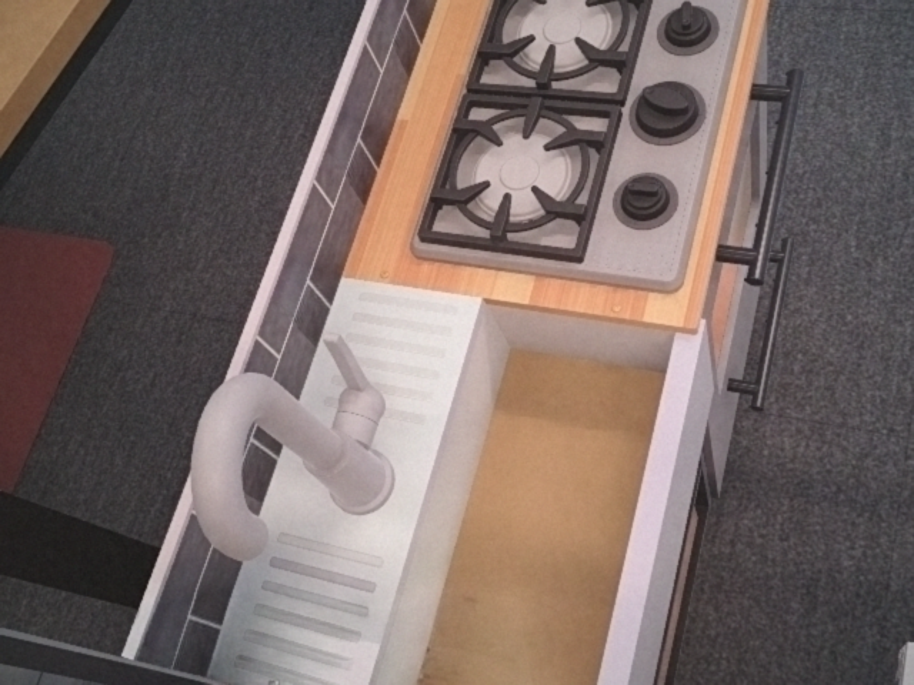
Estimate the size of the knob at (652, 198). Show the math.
Actual size ≈ 3.5 cm
Edge pixels: (621, 198), (669, 198)
Apparent size = 669 - 621 = 48 px
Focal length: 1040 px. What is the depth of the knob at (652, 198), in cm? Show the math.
Depth = focal length × actual size / apparent size = 1040 × 3.5 / 48 = 75.8 cm
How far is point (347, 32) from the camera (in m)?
1.650
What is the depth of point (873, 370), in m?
1.219
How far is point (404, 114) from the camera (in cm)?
88.1
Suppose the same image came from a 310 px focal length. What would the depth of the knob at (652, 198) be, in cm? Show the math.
Depth = focal length × actual size / apparent size = 310 × 3.5 / 48 = 22.6 cm
